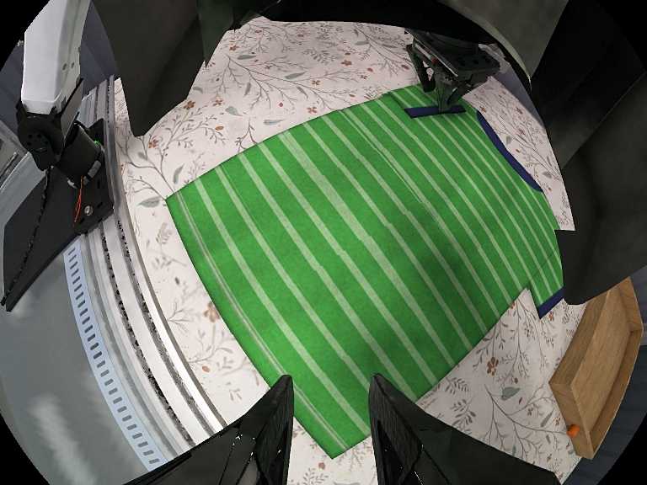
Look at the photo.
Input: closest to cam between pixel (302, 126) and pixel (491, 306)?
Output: Pixel (491, 306).
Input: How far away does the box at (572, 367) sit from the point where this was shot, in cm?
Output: 17.8 cm.
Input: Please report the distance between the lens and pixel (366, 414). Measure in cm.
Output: 18.5 cm.
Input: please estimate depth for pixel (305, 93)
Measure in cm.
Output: 30.2 cm.
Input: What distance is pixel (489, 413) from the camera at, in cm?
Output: 18.9 cm.
